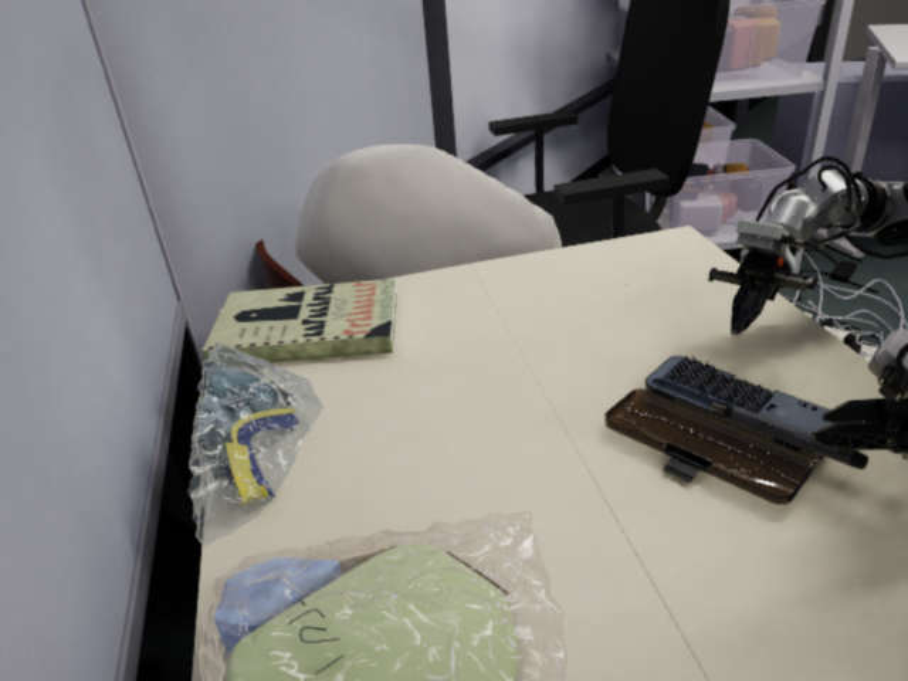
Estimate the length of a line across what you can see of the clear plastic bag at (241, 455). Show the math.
Real size ≈ 11.0 cm
Endpoints: (193, 429), (284, 478)
Size in pixels = √((284 − 193)² + (478 − 429)²) = 103 px
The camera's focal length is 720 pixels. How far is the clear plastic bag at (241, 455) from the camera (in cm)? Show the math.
Depth = focal length × real size ÷ size in pixels = 720 × 11.0 ÷ 103 = 76.9 cm
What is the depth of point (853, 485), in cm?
71.3
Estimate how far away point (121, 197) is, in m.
1.020
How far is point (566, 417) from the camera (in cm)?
83.6
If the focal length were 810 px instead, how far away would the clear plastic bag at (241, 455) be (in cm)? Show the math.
Depth = focal length × real size ÷ size in pixels = 810 × 11.0 ÷ 103 = 86.5 cm
